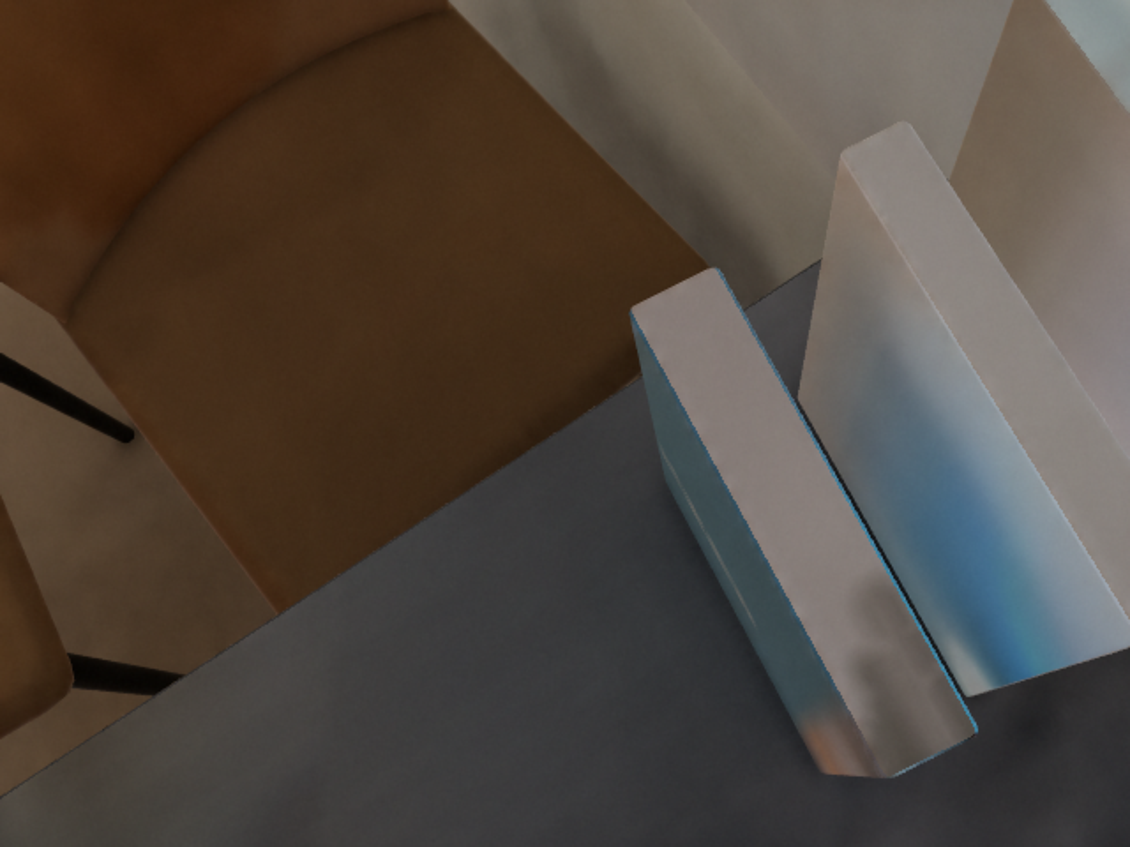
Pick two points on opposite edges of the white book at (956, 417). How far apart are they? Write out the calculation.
Real span ≈ 14.9 cm
Opposite edges: (833, 198), (1092, 658)
Apparent span = √((1092 - 833)² + (658 - 198)²) = 528 px
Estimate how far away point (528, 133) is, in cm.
92.2
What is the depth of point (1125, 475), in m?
0.308
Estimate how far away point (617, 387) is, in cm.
88.5
